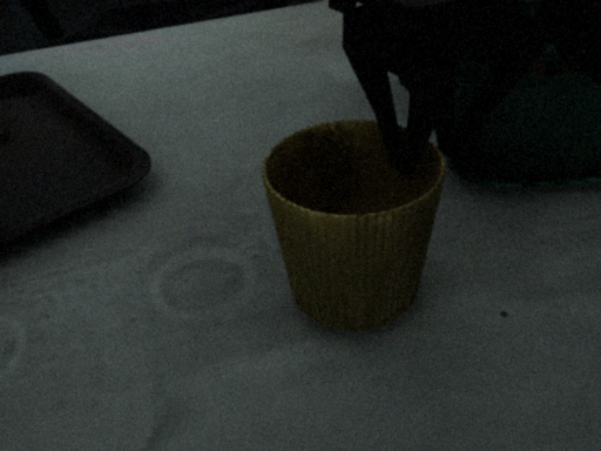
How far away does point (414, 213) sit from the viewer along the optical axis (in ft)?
0.94

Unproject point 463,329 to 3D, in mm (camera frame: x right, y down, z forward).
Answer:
(94, 60, 340)

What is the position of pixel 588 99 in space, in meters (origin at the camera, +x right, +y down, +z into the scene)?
(0.189, -0.083, 0.386)

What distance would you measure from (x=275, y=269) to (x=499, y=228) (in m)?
0.16

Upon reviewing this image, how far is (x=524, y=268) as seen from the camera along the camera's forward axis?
377mm

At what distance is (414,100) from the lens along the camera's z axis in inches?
11.00

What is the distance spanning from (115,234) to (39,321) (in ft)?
0.29

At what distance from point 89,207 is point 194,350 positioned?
0.567ft

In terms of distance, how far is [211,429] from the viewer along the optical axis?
0.30 metres

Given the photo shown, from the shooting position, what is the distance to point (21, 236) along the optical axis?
1.398 feet

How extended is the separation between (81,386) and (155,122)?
310 mm

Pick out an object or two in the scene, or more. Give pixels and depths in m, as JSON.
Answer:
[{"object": "gold flower pot", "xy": [344, 196], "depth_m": 0.378}]

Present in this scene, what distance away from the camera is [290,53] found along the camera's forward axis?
26.99 inches

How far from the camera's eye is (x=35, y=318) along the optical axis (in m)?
0.37

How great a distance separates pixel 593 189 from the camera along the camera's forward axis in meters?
0.44

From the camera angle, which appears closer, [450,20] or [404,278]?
[450,20]

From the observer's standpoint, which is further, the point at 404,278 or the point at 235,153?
the point at 235,153

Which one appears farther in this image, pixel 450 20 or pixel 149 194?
pixel 149 194
